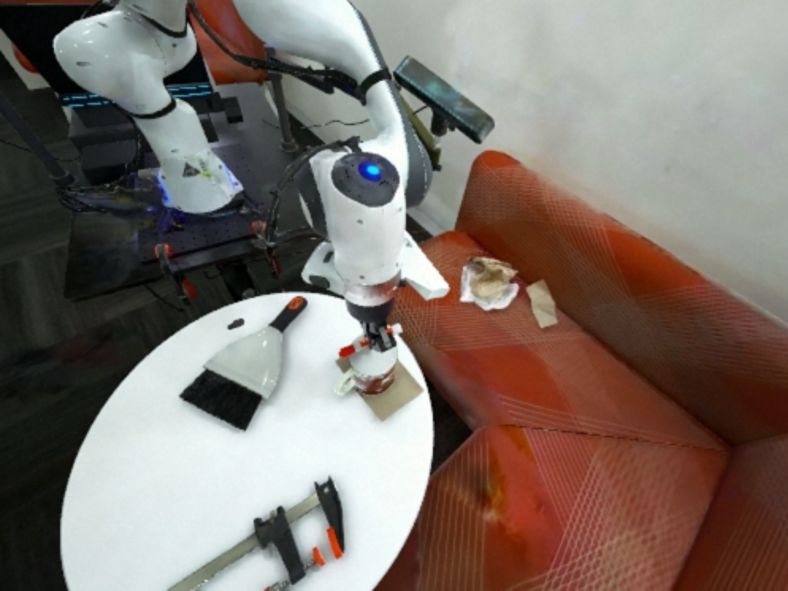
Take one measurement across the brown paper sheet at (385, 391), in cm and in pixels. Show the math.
True size ≈ 10.4 cm
Endpoints: (368, 404), (410, 374)
Size in the image = √((410 - 368)² + (404 - 374)²) = 52 px
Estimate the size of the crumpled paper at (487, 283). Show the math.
True size ≈ 20.8 cm
Endpoints: (461, 275), (516, 292)
Size in the image = √((516 - 461)² + (292 - 275)²) = 58 px
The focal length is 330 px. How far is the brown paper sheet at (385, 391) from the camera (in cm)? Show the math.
Depth = focal length × true size / size in the image = 330 × 10.4 / 52 = 66.0 cm
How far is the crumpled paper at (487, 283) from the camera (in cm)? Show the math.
Depth = focal length × true size / size in the image = 330 × 20.8 / 58 = 118.3 cm
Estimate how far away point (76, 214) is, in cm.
83.7
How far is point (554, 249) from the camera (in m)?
1.124
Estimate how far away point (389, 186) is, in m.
0.325
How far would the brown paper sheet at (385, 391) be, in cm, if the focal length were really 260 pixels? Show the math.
Depth = focal length × true size / size in the image = 260 × 10.4 / 52 = 52.0 cm
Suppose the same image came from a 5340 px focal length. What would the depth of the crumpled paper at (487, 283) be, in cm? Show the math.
Depth = focal length × true size / size in the image = 5340 × 20.8 / 58 = 1915.0 cm
